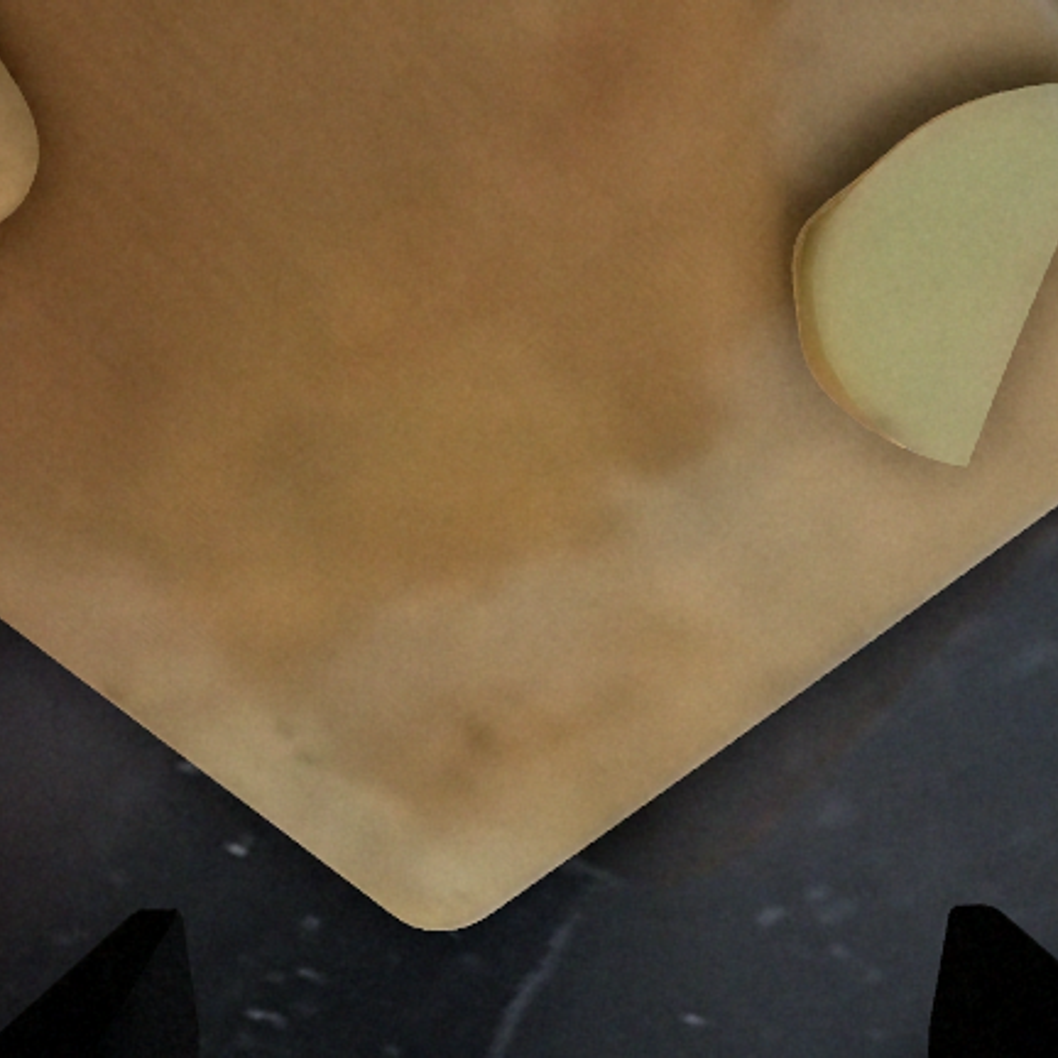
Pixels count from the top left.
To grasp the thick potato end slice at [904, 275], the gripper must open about 0.028 m.
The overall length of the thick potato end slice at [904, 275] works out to 0.042 m.
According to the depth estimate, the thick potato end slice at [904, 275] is 0.191 m from the camera.
